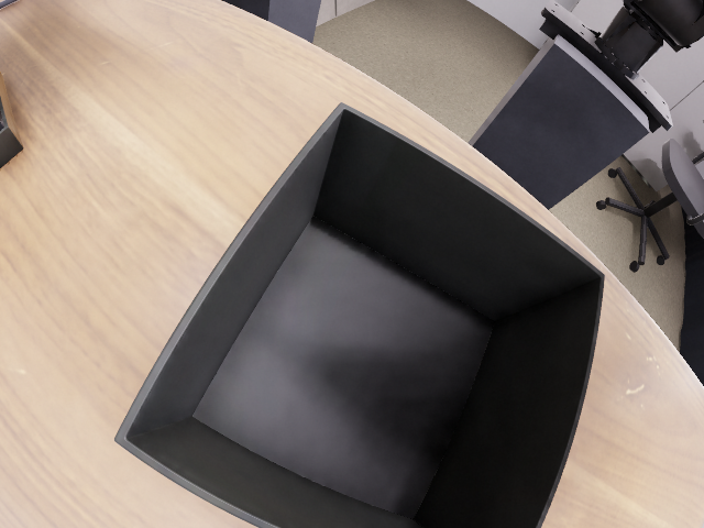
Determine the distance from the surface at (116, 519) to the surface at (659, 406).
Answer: 10.9 inches
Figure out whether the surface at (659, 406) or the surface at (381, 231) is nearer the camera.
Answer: The surface at (381, 231)
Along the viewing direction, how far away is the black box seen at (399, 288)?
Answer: 5.1 inches
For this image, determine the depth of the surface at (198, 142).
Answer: 5.3 inches
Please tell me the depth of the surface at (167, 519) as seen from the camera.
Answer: 3.3 inches
